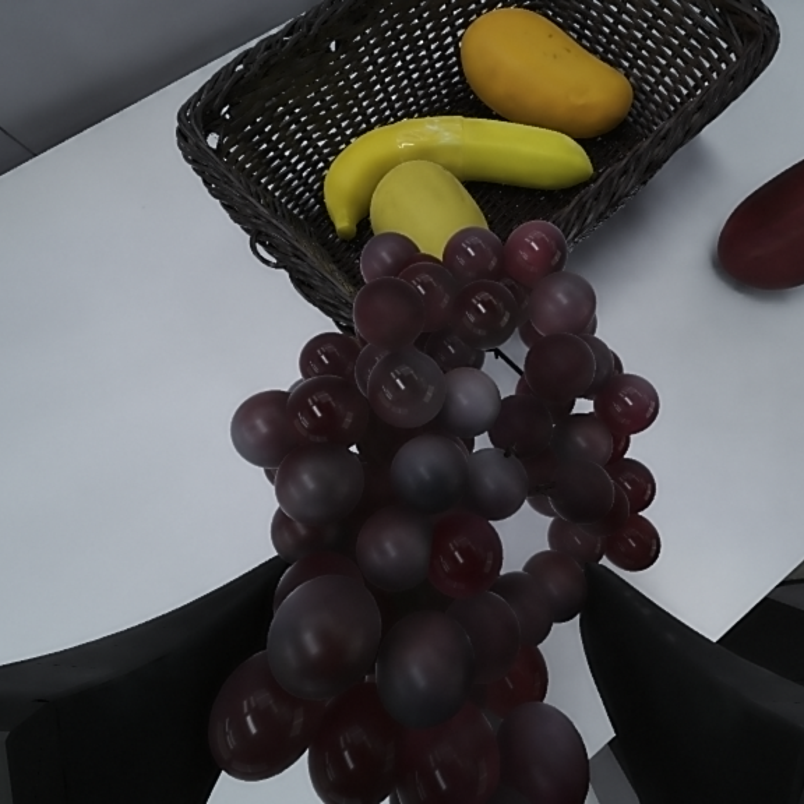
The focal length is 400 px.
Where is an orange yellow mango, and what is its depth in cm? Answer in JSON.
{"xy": [572, 105], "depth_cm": 26.1}
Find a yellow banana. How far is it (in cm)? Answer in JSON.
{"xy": [422, 141], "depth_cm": 24.8}
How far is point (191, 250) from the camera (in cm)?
29.2
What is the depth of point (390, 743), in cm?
7.1
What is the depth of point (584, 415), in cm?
12.0
